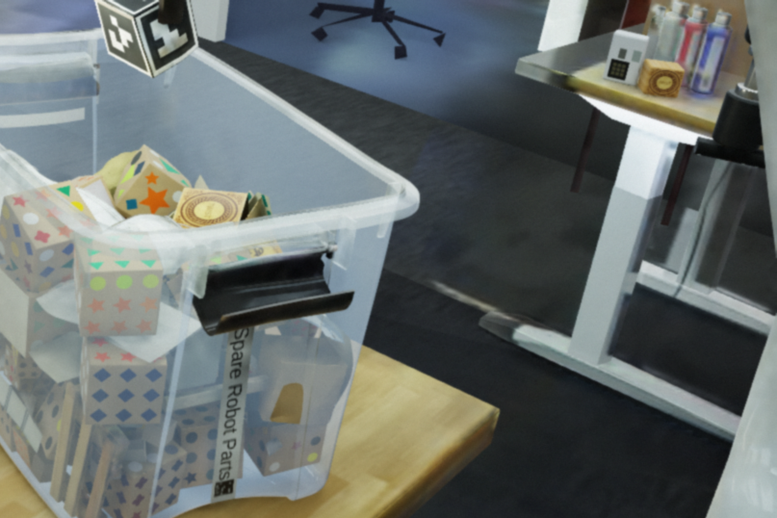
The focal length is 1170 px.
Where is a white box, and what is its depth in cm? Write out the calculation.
Pixel: (634, 44)
Opposite edges: (619, 83), (632, 32)
Size in the image = sqrt((632 - 619)^2 + (83 - 32)^2) = 53 px
Real size ≈ 10.5 cm
Distance = focal length * real size / size in the image = 1170 * 10.5 / 53 = 231.8 cm
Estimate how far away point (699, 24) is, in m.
2.408
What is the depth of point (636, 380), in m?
2.675
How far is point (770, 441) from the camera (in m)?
0.546
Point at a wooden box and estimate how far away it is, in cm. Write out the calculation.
Pixel: (661, 80)
Opposite edges: (640, 75), (681, 81)
Size in the image = sqrt((681 - 640)^2 + (81 - 75)^2) = 41 px
Real size ≈ 8.2 cm
Distance = focal length * real size / size in the image = 1170 * 8.2 / 41 = 234.0 cm
